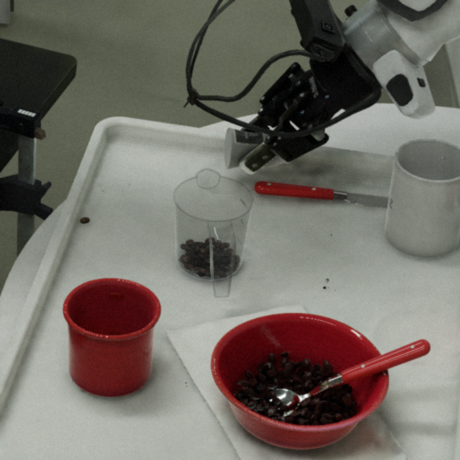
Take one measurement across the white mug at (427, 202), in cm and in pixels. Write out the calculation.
Real size: about 12.6 cm
Opposite edges: (420, 256), (436, 139)
Apparent size = sqrt((436 - 420)^2 + (256 - 139)^2) = 118 px
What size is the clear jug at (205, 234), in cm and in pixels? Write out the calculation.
Real size: about 11.1 cm
Opposite edges: (197, 278), (218, 173)
Apparent size = sqrt((218 - 197)^2 + (278 - 173)^2) = 107 px
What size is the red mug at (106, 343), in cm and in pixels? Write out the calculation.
Real size: about 11.3 cm
Opposite edges: (98, 395), (117, 278)
Apparent size = sqrt((117 - 98)^2 + (395 - 278)^2) = 119 px
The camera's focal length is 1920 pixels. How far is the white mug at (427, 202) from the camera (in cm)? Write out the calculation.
Distance = focal length * real size / apparent size = 1920 * 12.6 / 118 = 205.0 cm
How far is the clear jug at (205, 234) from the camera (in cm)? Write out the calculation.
Distance = focal length * real size / apparent size = 1920 * 11.1 / 107 = 199.2 cm
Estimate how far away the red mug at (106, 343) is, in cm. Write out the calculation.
Distance = focal length * real size / apparent size = 1920 * 11.3 / 119 = 182.3 cm
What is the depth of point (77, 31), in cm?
375.9
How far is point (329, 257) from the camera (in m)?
2.014
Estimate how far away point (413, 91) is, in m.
1.979
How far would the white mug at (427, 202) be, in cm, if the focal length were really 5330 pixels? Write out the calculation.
Distance = focal length * real size / apparent size = 5330 * 12.6 / 118 = 569.1 cm
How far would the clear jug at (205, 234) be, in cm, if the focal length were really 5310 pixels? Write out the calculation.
Distance = focal length * real size / apparent size = 5310 * 11.1 / 107 = 550.9 cm
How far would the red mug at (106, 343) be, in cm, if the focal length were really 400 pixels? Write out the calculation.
Distance = focal length * real size / apparent size = 400 * 11.3 / 119 = 38.0 cm
